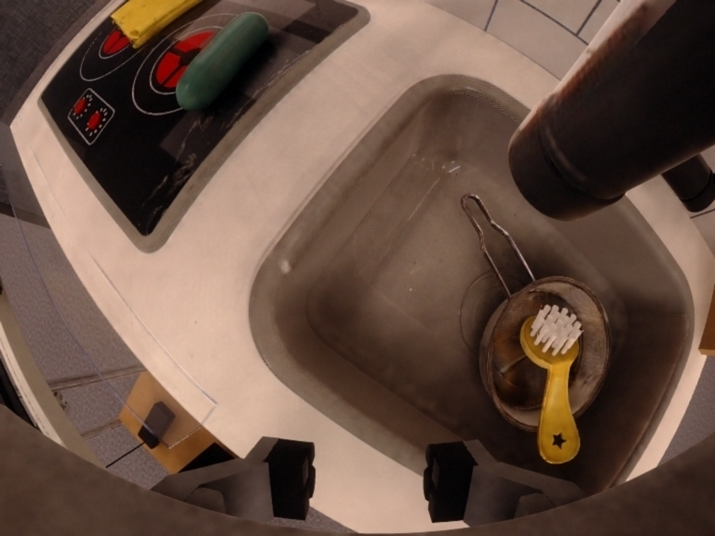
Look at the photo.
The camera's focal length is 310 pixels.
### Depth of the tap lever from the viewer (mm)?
87 millimetres

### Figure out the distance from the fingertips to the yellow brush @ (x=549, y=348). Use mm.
138 millimetres

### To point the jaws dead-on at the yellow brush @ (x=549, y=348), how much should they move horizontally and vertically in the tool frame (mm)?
right by 109 millimetres / up by 16 millimetres

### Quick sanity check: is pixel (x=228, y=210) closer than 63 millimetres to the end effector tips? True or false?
false

